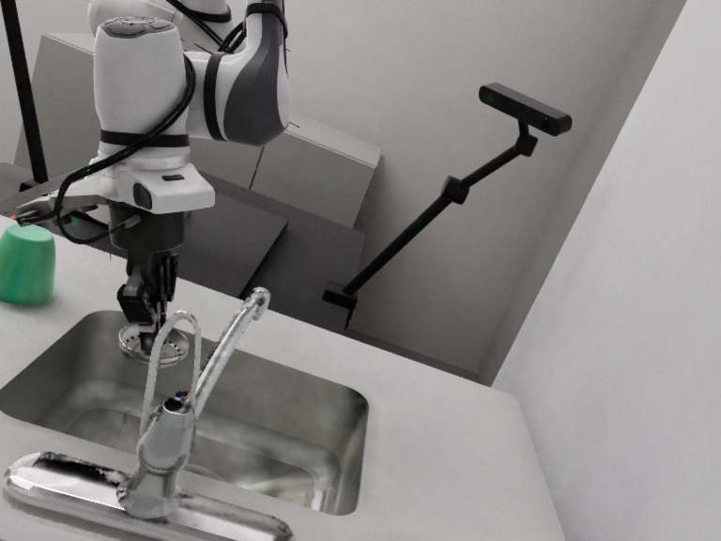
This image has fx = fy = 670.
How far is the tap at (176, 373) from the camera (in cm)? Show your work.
Physical size ≈ 13.2 cm
Endpoints: (162, 469), (186, 312)
Size in the image = √((186 − 162)² + (469 − 312)²) = 159 px
Depth = focal length × physical size ÷ size in the image = 670 × 13.2 ÷ 159 = 55.6 cm
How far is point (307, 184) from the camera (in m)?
2.452
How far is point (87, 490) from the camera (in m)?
0.570
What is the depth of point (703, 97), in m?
0.883
